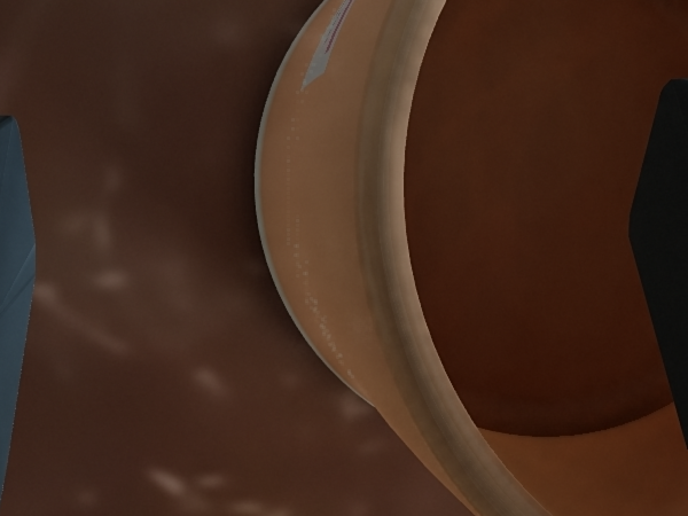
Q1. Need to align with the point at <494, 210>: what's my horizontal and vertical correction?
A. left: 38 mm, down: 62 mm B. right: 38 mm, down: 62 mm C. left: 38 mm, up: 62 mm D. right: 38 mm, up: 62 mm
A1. B. right: 38 mm, down: 62 mm

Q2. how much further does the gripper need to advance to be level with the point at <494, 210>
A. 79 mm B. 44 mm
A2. A. 79 mm

